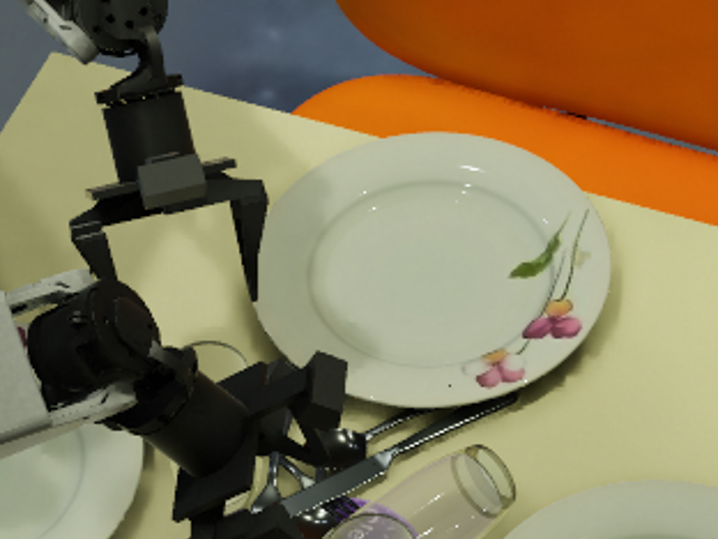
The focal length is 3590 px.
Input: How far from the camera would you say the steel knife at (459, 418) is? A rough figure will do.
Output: 9 ft
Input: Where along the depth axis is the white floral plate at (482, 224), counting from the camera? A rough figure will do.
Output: 9 ft
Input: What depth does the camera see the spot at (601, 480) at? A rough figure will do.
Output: 9 ft
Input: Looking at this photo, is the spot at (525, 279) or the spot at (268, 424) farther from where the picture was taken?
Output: the spot at (525, 279)
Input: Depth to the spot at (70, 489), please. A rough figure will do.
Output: 9 ft
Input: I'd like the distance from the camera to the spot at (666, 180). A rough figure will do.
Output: 10 ft
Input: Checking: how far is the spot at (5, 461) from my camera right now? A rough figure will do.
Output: 9 ft
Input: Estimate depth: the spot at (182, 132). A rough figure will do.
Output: 8 ft
